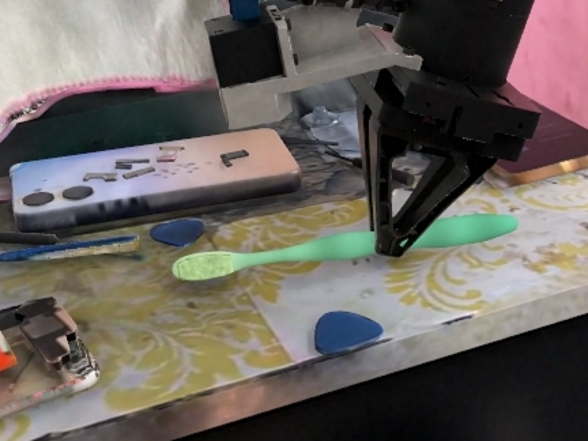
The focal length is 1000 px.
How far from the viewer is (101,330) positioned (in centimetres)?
47.4

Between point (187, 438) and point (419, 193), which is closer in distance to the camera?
point (187, 438)

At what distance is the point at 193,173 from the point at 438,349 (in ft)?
0.657

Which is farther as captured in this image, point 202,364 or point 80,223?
point 80,223

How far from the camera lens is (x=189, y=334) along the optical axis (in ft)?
1.530

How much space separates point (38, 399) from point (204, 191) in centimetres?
19.0

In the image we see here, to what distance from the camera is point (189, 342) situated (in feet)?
1.510

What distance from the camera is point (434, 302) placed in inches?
18.80

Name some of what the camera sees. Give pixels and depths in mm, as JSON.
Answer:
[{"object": "green toothbrush", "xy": [192, 267], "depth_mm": 486}, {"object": "blue pick", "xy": [340, 324], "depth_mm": 461}, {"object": "pastel phone", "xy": [270, 162], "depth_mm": 601}]

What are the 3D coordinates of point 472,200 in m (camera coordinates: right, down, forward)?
(0.103, -0.011, 0.572)

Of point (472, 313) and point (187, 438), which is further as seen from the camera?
point (472, 313)

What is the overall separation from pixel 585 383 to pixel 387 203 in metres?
0.148

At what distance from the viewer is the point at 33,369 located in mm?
445

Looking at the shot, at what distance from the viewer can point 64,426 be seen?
41.1cm

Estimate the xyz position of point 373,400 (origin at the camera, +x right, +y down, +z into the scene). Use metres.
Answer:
(0.037, 0.085, 0.469)

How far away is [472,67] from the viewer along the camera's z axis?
44.7 centimetres

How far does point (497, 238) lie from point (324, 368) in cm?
14.1

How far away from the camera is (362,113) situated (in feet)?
1.597
